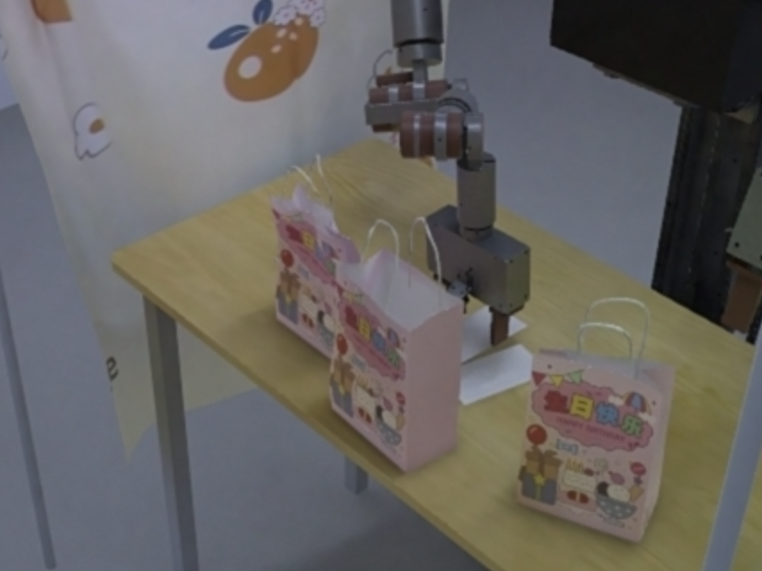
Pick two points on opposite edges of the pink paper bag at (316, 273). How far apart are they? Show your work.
Actual span ≈ 25.4 cm
Opposite edges: (311, 166), (321, 352)
Span in pixels = sqrt((321 - 311)^2 + (352 - 166)^2) = 186 px
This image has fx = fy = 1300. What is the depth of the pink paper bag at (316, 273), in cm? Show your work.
Depth = focal length * actual span / span in pixels = 1300 * 25.4 / 186 = 177.5 cm
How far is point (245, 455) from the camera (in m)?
2.670
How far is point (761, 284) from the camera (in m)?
1.195
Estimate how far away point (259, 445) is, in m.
2.696
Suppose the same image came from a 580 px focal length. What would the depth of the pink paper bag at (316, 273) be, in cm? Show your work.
Depth = focal length * actual span / span in pixels = 580 * 25.4 / 186 = 79.2 cm
